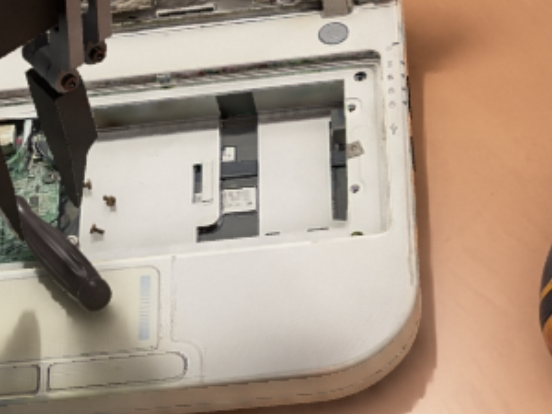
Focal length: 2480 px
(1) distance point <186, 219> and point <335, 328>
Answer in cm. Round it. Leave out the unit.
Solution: 9
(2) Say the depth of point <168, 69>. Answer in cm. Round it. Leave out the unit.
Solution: 96
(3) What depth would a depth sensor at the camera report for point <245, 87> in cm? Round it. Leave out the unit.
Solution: 96
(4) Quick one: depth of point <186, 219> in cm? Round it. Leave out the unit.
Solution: 93
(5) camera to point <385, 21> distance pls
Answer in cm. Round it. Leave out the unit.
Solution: 96
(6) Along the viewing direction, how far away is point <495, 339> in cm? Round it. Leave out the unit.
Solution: 88
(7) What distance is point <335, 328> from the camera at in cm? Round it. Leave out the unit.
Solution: 87
